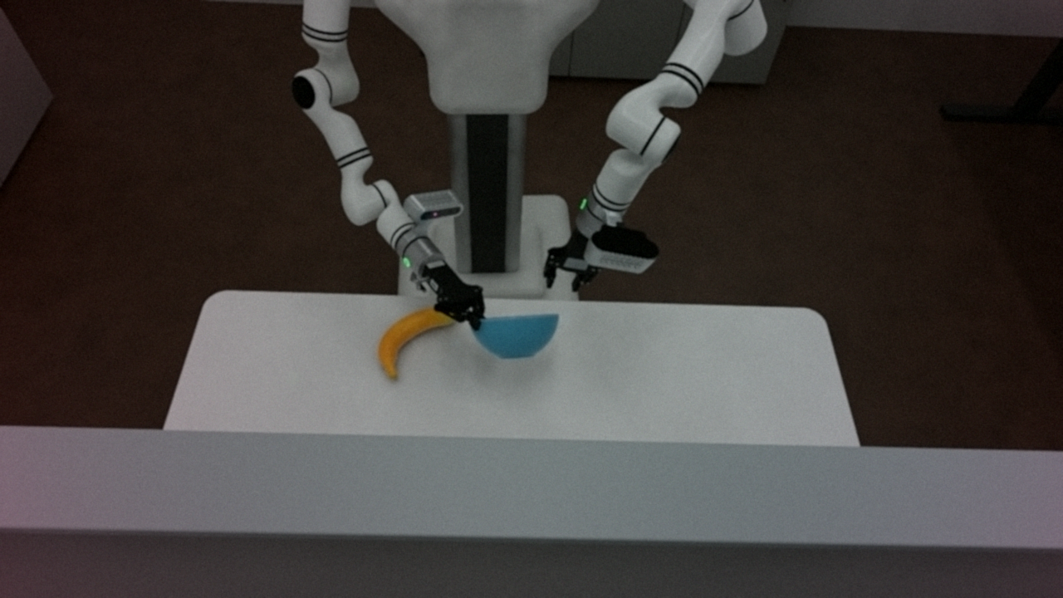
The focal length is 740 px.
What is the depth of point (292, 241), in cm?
247.3
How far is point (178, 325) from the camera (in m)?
2.260
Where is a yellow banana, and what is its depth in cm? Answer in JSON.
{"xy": [410, 321], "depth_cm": 135.8}
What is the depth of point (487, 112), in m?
1.332
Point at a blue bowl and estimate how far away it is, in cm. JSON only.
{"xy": [497, 338], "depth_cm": 114.7}
